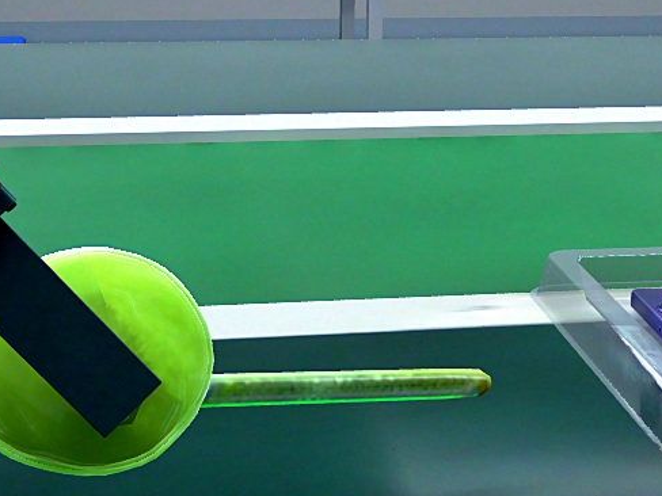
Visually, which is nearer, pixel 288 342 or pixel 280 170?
pixel 288 342

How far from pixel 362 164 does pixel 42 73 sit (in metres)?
0.456

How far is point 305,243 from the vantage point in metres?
0.981

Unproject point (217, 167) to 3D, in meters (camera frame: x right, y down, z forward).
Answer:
(-0.084, -0.060, 1.182)

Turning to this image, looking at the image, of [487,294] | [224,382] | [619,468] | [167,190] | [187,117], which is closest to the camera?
[224,382]

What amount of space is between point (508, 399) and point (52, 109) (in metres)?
0.745

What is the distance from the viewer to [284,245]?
3.197ft

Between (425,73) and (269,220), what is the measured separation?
1.809 ft

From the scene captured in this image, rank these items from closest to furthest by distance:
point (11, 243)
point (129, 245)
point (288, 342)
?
point (11, 243) < point (288, 342) < point (129, 245)

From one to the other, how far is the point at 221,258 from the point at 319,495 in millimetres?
360

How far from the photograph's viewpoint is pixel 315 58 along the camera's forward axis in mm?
1630

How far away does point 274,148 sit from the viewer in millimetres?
1249

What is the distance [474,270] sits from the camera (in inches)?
36.48

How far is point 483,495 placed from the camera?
60.4cm

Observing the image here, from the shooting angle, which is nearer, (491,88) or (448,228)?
(448,228)

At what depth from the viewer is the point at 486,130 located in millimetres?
1302

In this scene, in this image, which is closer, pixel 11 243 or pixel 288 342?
pixel 11 243

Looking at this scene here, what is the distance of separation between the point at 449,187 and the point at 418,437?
19.10 inches

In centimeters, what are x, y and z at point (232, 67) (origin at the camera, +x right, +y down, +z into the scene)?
(-9.8, -18.0, 157.4)

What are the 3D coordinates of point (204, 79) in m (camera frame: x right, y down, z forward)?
(-0.120, -0.160, 1.503)

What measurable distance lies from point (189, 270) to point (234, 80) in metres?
0.600

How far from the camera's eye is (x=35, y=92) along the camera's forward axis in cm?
142.5

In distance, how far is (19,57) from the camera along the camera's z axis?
63.69 inches
